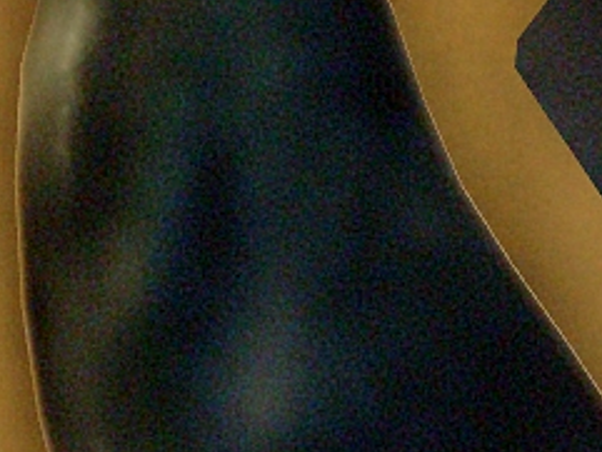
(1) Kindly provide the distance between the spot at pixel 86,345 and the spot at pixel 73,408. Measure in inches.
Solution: 0.2 inches
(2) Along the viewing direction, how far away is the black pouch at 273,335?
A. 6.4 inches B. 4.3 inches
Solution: B
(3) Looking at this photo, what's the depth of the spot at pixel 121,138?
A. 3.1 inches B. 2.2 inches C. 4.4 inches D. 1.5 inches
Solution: C
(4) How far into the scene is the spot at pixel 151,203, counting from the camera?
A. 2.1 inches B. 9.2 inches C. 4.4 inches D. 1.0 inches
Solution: C
